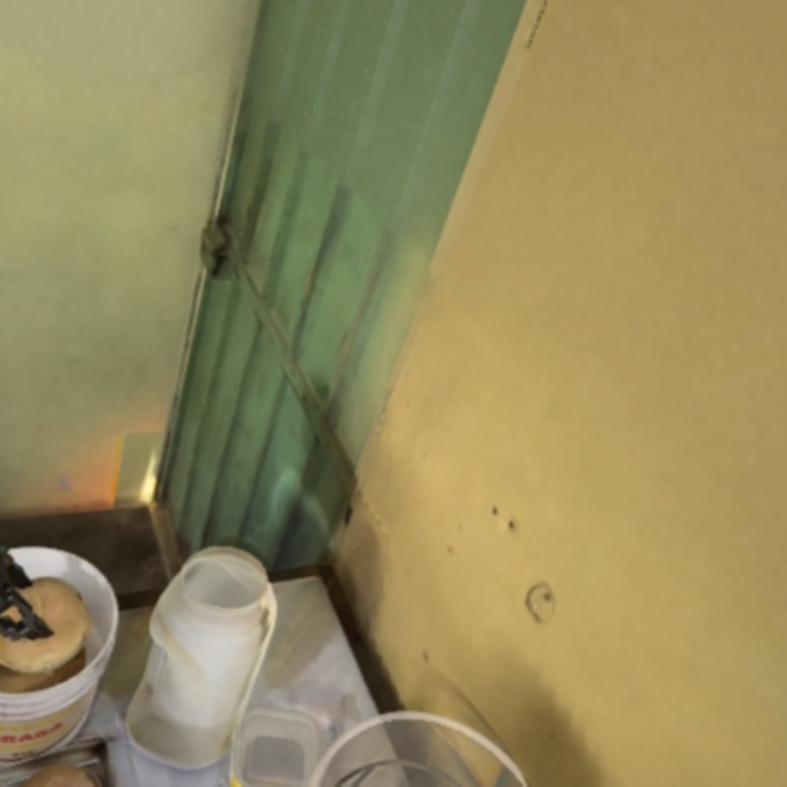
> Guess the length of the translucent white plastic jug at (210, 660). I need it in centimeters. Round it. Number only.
30
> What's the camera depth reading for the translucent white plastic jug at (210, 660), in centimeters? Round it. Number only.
98
